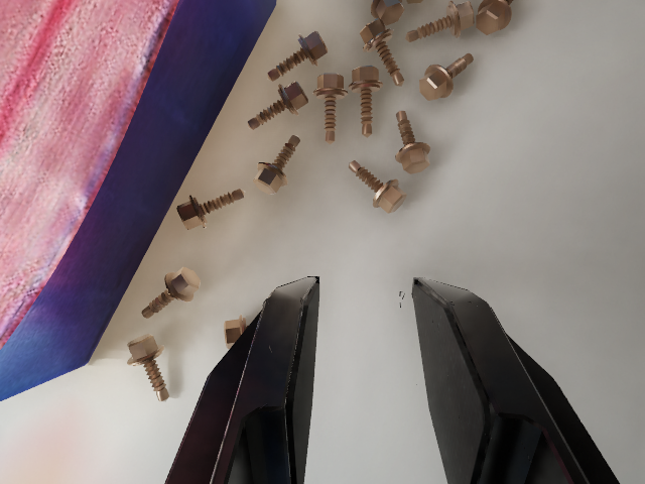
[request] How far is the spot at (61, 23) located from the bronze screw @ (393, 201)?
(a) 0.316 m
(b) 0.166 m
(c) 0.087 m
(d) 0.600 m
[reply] c
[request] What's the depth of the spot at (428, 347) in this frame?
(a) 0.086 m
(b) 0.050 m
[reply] a
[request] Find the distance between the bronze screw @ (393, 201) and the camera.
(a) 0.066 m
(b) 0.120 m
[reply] b
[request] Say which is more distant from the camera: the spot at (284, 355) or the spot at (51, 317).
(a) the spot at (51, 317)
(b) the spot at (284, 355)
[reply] a
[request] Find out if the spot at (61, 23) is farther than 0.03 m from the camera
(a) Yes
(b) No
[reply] a
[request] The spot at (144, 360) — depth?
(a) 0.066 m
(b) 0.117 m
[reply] b
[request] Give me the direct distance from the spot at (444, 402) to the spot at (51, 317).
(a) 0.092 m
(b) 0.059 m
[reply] a
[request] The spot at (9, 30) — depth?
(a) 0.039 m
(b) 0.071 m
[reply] b
